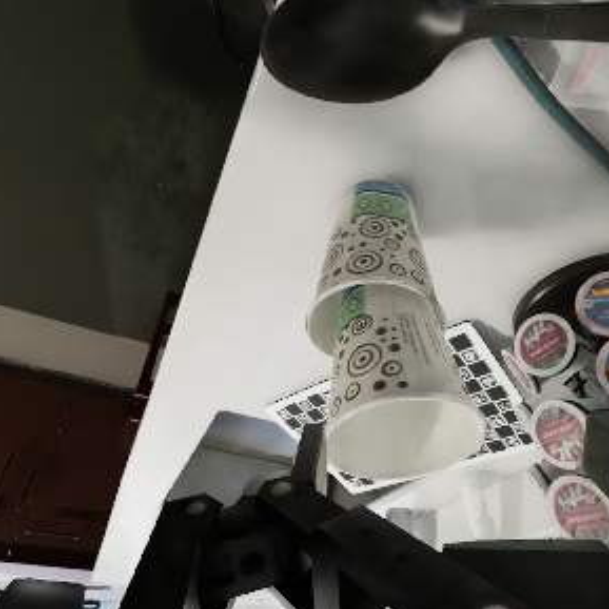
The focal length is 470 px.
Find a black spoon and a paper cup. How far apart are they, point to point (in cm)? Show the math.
Black spoon: pixel (361, 17), depth ≈ 25.1 cm
Paper cup: pixel (384, 348), depth ≈ 24.5 cm
Gap across the image ≈ 17.7 cm
Depth gap = 25.1 - 24.5 = 0.6 cm
Straight-line distance = sqrt(gap across the image^2 + depth gap^2) = sqrt(17.7^2 + 0.6^2) = 17.7 cm
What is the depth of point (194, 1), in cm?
97.7
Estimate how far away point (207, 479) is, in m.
1.115
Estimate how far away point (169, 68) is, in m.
1.086
